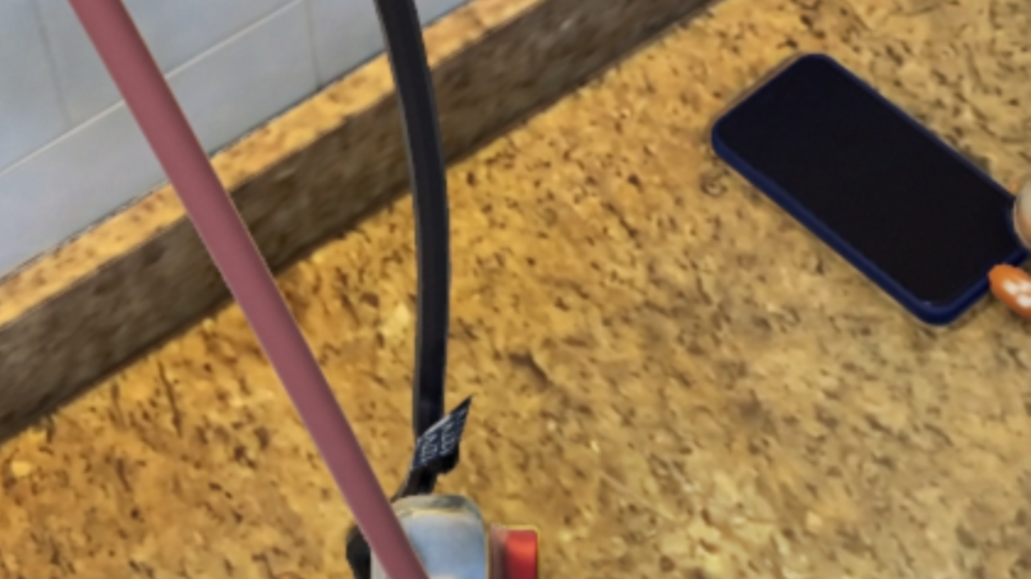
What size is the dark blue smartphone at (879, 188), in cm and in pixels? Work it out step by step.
Physical size ~ 14.3 cm
Opposite edges: (756, 89), (988, 275)
Apparent size = sqrt((988 - 756)**2 + (275 - 89)**2) = 297 px
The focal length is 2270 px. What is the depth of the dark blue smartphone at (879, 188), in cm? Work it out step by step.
Depth = focal length * physical size / apparent size = 2270 * 14.3 / 297 = 109.3 cm
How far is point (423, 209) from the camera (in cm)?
53.1
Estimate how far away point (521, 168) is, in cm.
107.7
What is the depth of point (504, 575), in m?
0.536
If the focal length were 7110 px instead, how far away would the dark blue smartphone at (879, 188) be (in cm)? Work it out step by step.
Depth = focal length * physical size / apparent size = 7110 * 14.3 / 297 = 342.3 cm
